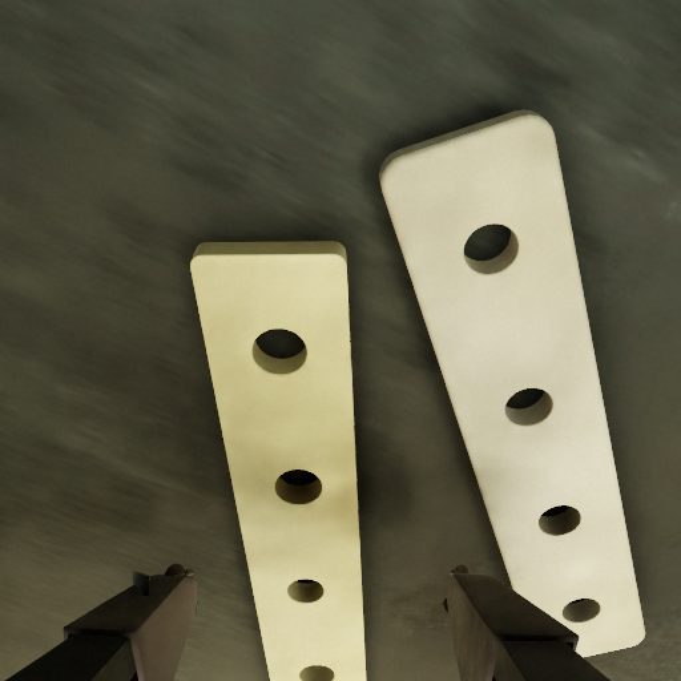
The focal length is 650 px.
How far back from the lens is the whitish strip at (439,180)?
The whitish strip at (439,180) sits 111 mm from the camera.
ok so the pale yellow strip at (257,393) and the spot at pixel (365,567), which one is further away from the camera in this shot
Between the spot at pixel (365,567) and the pale yellow strip at (257,393), the one that lies farther from the camera is the spot at pixel (365,567).
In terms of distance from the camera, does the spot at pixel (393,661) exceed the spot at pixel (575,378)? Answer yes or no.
yes
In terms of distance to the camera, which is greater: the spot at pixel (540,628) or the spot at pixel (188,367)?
When the spot at pixel (540,628) and the spot at pixel (188,367) are compared by camera distance, the farther is the spot at pixel (188,367).
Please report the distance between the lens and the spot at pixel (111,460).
The spot at pixel (111,460) is at a depth of 152 mm.
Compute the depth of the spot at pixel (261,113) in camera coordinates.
Along the camera's viewing axis, the spot at pixel (261,113) is 112 mm out.
